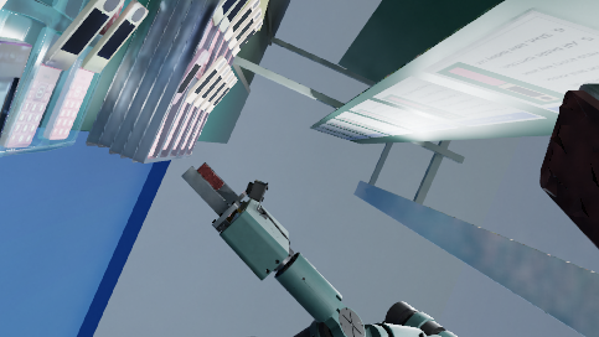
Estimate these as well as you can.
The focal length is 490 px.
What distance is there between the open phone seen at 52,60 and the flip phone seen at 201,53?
They're about 289 mm apart.
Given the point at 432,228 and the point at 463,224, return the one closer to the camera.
The point at 463,224 is in front.
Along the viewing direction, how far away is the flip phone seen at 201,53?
Maybe 766 mm.
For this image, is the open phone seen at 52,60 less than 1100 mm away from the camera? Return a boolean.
True
